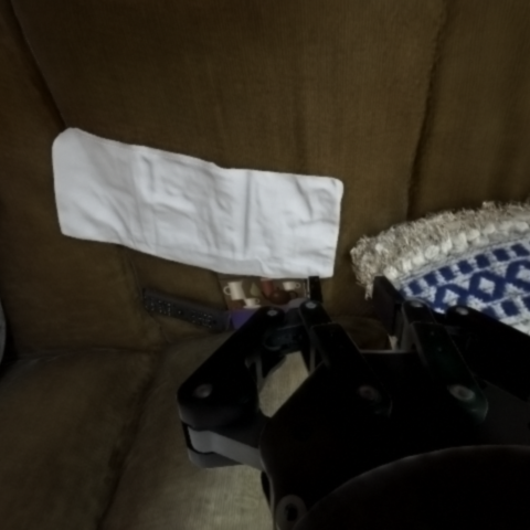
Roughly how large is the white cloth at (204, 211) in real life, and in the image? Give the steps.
Physical size: about 45.4 cm
Edge pixels: (54, 182), (337, 237)
Apparent size = sqrt((337 - 54)^2 + (237 - 182)^2) = 288 px
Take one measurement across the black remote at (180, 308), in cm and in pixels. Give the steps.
Physical size: about 17.6 cm
Edge pixels: (142, 297), (229, 322)
Apparent size = sqrt((229 - 142)^2 + (322 - 297)^2) = 91 px
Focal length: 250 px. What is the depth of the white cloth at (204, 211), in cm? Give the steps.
Depth = focal length * physical size / apparent size = 250 * 45.4 / 288 = 39.4 cm
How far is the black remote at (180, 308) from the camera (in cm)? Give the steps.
Depth = focal length * physical size / apparent size = 250 * 17.6 / 91 = 48.4 cm
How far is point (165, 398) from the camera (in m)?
0.438
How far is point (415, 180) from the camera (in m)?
0.400
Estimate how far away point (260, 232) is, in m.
0.410
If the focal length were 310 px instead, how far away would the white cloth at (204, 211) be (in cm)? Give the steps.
Depth = focal length * physical size / apparent size = 310 * 45.4 / 288 = 48.9 cm
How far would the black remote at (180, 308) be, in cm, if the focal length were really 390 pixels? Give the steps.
Depth = focal length * physical size / apparent size = 390 * 17.6 / 91 = 75.4 cm
